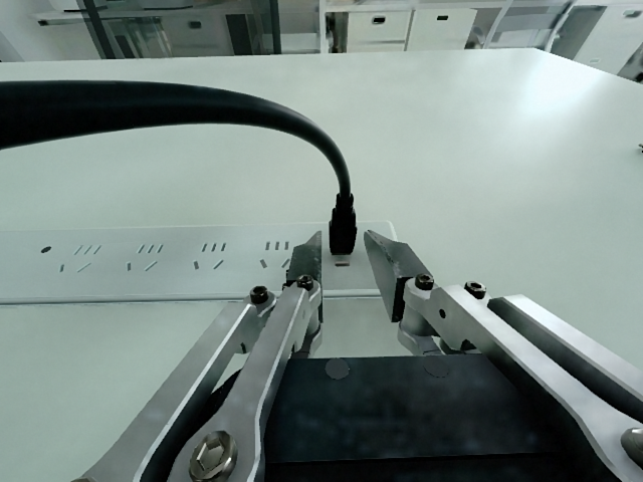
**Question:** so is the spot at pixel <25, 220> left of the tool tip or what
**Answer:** yes

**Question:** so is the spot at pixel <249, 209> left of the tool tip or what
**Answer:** yes

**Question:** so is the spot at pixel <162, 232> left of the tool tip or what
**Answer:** yes

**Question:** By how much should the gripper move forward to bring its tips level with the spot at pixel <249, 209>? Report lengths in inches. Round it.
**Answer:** 2

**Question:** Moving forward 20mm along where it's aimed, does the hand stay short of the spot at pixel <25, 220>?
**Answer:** yes

